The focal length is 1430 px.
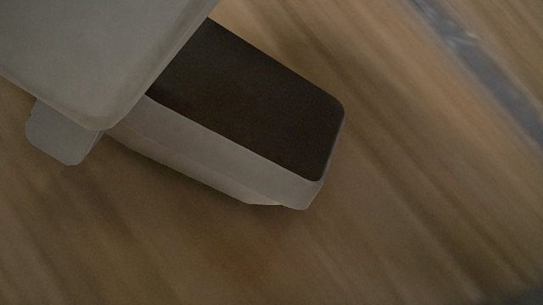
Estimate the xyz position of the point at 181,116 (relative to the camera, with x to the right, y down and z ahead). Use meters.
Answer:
(-0.025, -0.010, 0.398)

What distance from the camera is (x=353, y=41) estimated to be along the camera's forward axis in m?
0.51

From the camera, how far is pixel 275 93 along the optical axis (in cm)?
42.6

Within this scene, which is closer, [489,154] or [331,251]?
[331,251]

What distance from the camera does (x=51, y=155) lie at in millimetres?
382

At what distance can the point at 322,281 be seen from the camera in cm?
41.2

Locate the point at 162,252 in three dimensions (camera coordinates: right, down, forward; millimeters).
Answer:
(-30, 28, 391)

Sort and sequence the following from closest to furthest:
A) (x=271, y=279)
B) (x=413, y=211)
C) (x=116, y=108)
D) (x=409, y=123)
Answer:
(x=116, y=108) < (x=271, y=279) < (x=413, y=211) < (x=409, y=123)

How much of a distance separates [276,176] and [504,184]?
11.6 cm

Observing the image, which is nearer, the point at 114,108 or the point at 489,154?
the point at 114,108

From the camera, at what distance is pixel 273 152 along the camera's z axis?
0.40 metres

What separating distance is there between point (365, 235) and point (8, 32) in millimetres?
162

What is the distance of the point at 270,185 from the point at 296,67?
0.09 meters

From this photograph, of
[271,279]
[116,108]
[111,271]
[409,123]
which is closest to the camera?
[116,108]

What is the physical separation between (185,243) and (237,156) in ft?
0.09

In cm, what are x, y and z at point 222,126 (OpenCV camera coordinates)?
(-1.4, -0.7, 39.8)

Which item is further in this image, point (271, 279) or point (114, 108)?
point (271, 279)

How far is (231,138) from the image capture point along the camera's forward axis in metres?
0.40

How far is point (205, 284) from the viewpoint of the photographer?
0.39 metres

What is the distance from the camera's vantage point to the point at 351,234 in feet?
1.42

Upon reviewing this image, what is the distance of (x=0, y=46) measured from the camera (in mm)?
310

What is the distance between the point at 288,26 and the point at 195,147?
4.37 inches

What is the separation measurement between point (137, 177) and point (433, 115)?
13.4 centimetres
